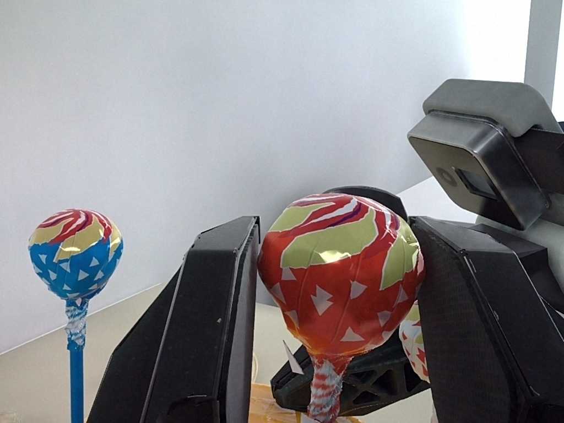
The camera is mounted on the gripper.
1. Compute the lateral displacement of the blue lollipop near x=61, y=256 from the center of the fingertips. Report lengths in centimetres. Roughly is fine. Positive means right.
-7
